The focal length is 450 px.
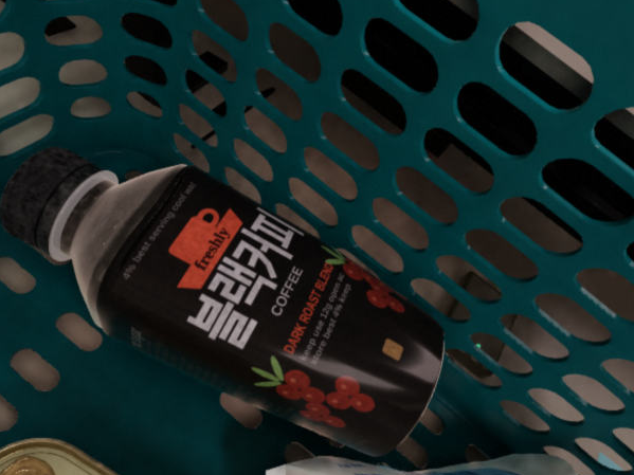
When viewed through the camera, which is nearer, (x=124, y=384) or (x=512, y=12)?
(x=512, y=12)

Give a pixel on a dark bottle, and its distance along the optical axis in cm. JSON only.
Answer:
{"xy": [191, 235], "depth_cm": 14.9}

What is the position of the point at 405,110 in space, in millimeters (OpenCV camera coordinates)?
(28, -40, 145)

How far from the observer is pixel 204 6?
30.9cm

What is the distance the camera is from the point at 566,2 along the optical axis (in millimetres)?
107

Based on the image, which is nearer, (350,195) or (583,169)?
(583,169)

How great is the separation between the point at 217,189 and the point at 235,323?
0.165 feet

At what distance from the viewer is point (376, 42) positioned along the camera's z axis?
154mm

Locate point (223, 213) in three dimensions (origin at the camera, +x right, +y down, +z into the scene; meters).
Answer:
(-0.033, -0.008, 0.157)

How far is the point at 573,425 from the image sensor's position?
184mm

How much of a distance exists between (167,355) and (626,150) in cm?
16.1

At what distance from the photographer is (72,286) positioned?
19.4 centimetres

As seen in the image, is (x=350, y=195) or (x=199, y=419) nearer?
(x=199, y=419)

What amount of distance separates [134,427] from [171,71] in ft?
0.481

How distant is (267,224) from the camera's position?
0.162 meters

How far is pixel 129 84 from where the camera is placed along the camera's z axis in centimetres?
19.9

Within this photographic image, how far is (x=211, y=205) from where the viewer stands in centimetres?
15.7

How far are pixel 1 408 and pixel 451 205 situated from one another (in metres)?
0.257
